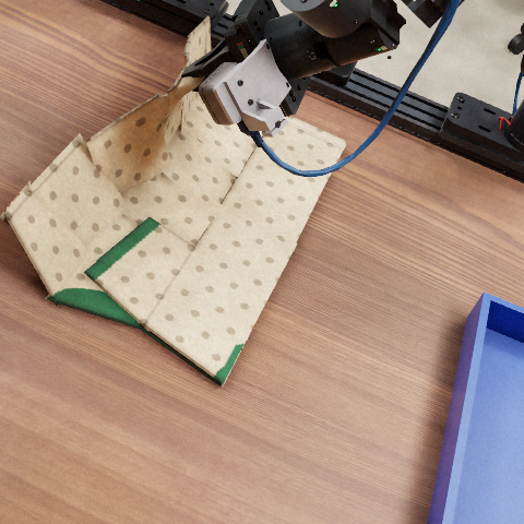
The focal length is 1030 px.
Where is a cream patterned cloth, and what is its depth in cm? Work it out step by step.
Location: (150, 180)
Edge pixels: (101, 129), (264, 307)
Apparent size = sqrt((264 - 101)**2 + (307 - 129)**2) = 241 px
Physical size ~ 22.4 cm
Depth = focal length * physical size / apparent size = 1030 * 22.4 / 241 = 95.7 cm
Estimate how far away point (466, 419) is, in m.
0.873
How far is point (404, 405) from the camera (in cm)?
92.2
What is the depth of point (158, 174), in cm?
102.3
